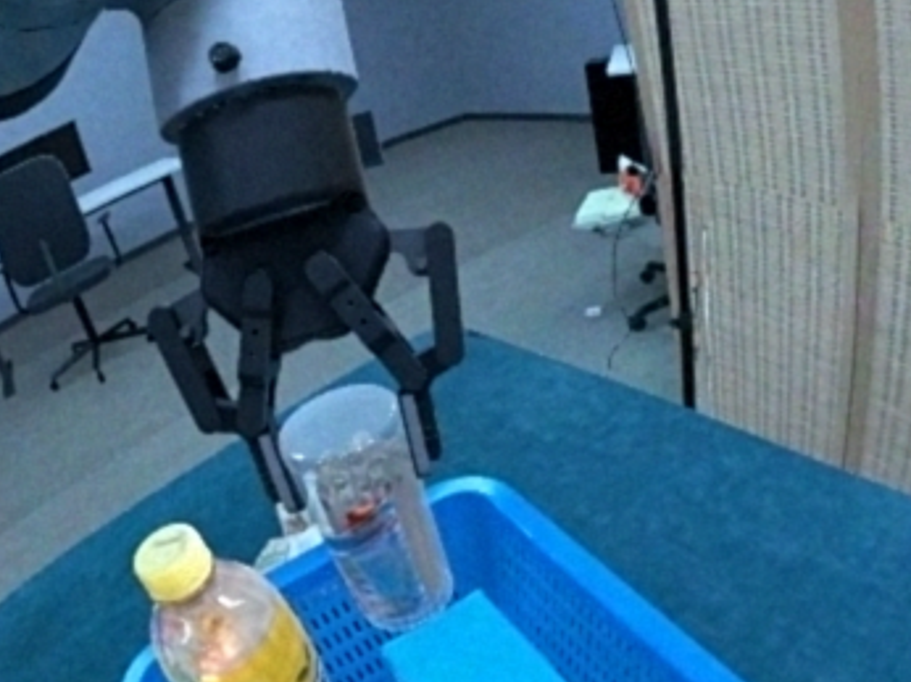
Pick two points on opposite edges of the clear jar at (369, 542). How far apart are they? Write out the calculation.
True size ≈ 5.0 cm
Endpoints: (332, 557), (434, 519)
Size in the image = sqrt((434 - 332)^2 + (557 - 519)^2) = 109 px
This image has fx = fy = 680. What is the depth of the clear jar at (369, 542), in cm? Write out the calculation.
Distance = focal length * true size / size in the image = 680 * 5.0 / 109 = 31.2 cm
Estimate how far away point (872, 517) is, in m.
0.473
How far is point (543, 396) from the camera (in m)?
0.681
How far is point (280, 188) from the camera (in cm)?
22.8
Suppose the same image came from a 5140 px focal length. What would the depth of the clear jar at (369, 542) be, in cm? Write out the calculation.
Distance = focal length * true size / size in the image = 5140 * 5.0 / 109 = 235.8 cm
